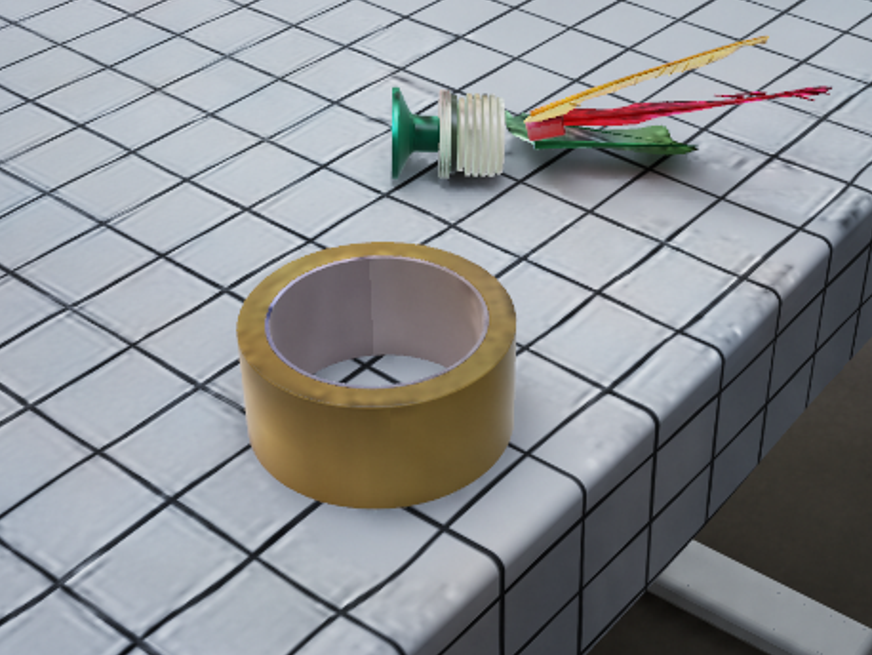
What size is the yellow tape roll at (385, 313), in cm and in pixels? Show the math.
Actual size ≈ 9.2 cm
Edge pixels: (242, 376), (515, 376)
Size in pixels = 515 − 242 = 273 px
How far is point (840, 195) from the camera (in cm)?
67.2
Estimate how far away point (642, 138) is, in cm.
69.1
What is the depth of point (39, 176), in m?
0.669
